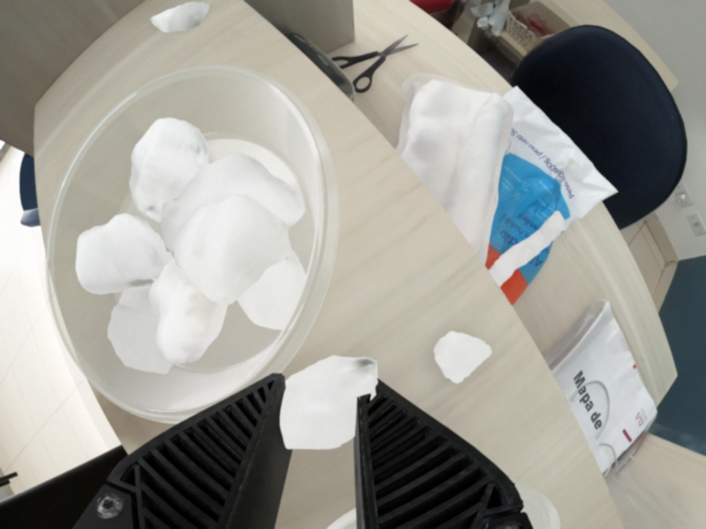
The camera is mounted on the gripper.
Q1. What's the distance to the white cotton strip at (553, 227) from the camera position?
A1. 14.2 inches.

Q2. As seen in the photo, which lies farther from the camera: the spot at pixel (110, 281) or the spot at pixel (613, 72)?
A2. The spot at pixel (613, 72).

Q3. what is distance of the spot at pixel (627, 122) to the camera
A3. 14.4 inches.

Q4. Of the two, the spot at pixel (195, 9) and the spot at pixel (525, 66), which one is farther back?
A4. The spot at pixel (525, 66).

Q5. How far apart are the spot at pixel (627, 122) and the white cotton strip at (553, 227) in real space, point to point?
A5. 12.2 inches.

